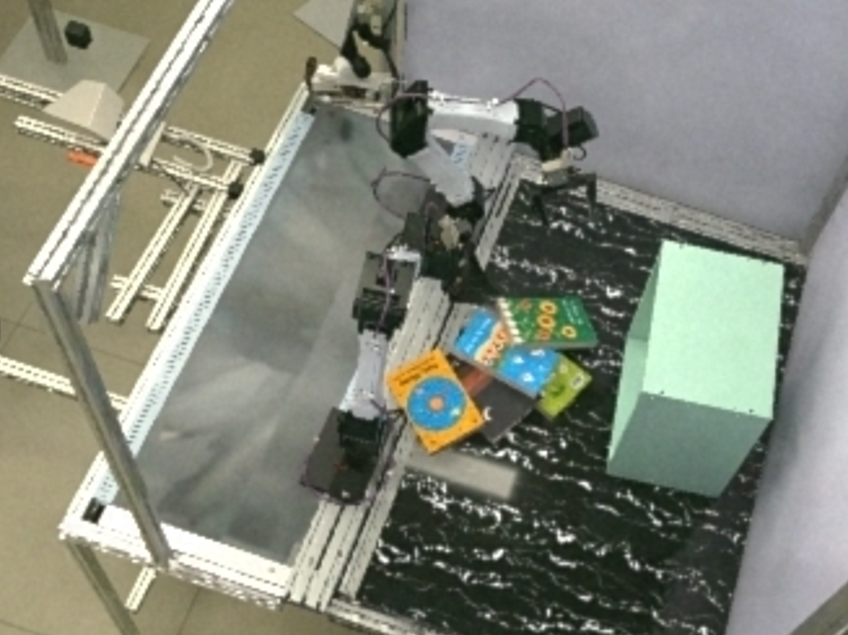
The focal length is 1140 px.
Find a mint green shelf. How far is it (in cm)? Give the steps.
Pixel: (685, 423)
Edge pixels: (676, 489), (723, 254)
Span in pixels = sqrt((723 - 676)**2 + (489 - 254)**2) = 240 px
Physical span ~ 48.5 cm
Depth = focal length * physical span / span in pixels = 1140 * 48.5 / 240 = 230.4 cm
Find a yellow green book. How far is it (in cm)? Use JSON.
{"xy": [574, 382], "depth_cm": 243.5}
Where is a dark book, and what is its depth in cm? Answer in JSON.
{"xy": [483, 387], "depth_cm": 239.8}
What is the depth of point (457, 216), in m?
2.488
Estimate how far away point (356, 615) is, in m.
2.221
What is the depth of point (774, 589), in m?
1.977
